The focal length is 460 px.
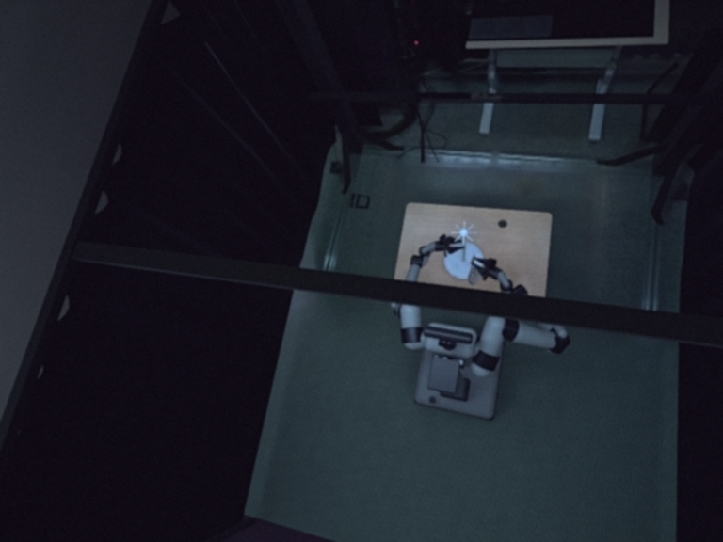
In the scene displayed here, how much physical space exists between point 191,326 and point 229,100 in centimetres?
108.6

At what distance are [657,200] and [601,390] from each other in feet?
3.985

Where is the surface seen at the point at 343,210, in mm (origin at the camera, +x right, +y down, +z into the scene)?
(-139, -460, 3460)

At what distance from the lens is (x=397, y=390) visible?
9.822ft

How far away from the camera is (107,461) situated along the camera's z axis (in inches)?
68.57

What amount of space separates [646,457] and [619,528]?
1.346ft

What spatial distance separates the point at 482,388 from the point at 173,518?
1745 millimetres

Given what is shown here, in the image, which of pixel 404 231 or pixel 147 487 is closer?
pixel 147 487

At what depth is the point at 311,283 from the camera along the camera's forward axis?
4.067 feet

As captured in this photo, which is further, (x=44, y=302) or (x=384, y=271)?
(x=384, y=271)

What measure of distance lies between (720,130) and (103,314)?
10.083 feet

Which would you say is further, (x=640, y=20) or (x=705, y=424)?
(x=640, y=20)

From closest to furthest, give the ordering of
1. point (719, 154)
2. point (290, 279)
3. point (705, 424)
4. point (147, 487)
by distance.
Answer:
point (290, 279) < point (147, 487) < point (705, 424) < point (719, 154)

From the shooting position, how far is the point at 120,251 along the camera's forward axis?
1.425m

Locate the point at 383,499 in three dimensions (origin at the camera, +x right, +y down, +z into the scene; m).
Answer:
(0.137, 1.414, 2.830)

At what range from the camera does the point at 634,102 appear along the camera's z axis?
2.341m

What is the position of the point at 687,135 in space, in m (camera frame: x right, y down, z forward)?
(1.815, -0.757, 2.542)

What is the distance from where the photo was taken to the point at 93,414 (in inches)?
65.67

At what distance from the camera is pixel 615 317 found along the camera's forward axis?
1037 mm

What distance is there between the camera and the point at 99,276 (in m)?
1.621

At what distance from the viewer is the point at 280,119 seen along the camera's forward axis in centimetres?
269.0

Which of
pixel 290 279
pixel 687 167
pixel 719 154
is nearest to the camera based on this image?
pixel 290 279

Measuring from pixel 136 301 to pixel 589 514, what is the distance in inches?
102.64
